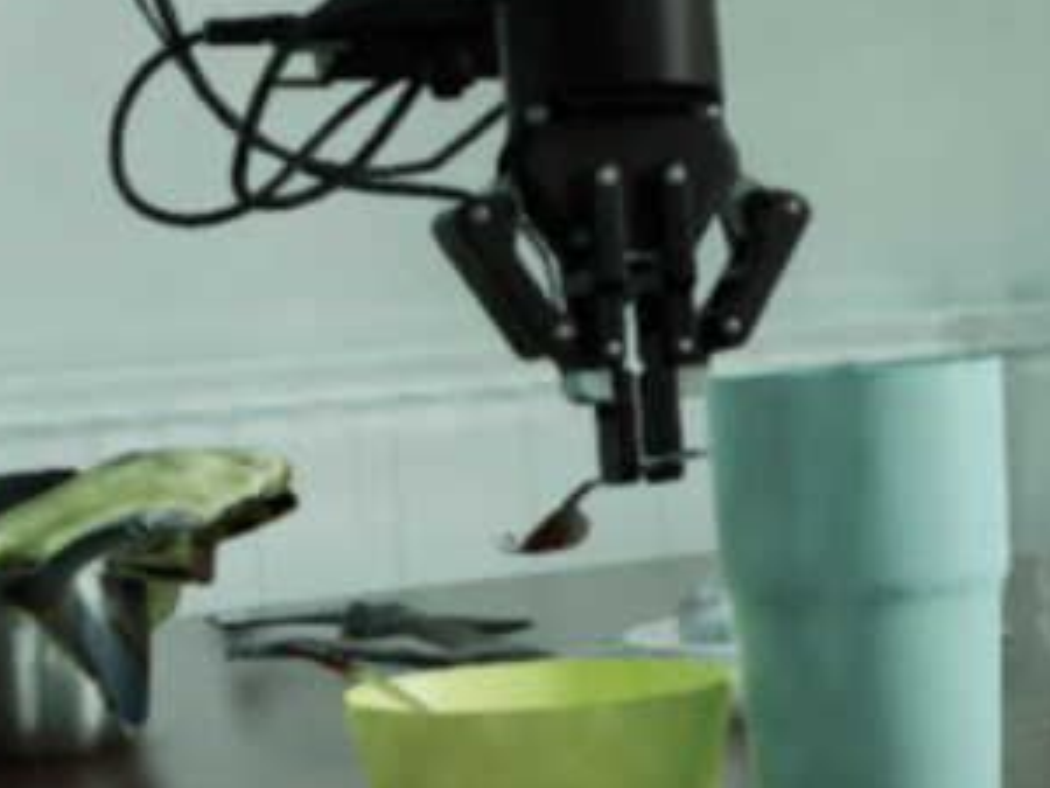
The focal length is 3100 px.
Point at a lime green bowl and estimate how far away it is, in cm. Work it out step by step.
Location: (642, 740)
Endpoints: (367, 782), (724, 755)
Apparent size = √((724 − 367)² + (782 − 755)²) = 358 px
True size ≈ 10.5 cm
Depth = focal length × true size / apparent size = 3100 × 10.5 / 358 = 90.9 cm
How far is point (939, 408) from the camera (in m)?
0.843
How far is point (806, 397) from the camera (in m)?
0.842
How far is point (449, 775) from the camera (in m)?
0.889
